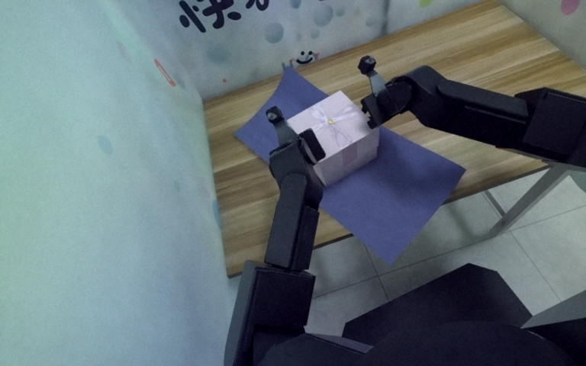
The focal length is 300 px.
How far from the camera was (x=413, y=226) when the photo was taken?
25.60 inches

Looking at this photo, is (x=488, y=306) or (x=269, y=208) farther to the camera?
(x=488, y=306)

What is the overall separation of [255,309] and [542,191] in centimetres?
99.3

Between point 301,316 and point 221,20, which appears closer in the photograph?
point 301,316

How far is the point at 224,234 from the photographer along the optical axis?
742mm

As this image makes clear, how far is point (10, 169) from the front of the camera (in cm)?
26.1

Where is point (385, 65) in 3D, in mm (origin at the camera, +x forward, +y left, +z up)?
(914, -283, 357)

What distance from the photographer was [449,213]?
139.0cm

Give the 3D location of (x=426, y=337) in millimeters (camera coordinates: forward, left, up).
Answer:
(200, -89, -103)

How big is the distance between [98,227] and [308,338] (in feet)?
0.867

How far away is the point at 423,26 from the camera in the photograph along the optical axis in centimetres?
96.7

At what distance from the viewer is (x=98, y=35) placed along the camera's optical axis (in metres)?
0.482

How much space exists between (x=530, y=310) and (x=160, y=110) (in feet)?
4.737

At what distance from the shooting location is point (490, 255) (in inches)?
49.97

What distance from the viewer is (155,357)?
0.356 meters

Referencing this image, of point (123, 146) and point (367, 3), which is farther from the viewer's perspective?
point (367, 3)

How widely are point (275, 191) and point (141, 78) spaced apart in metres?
0.386
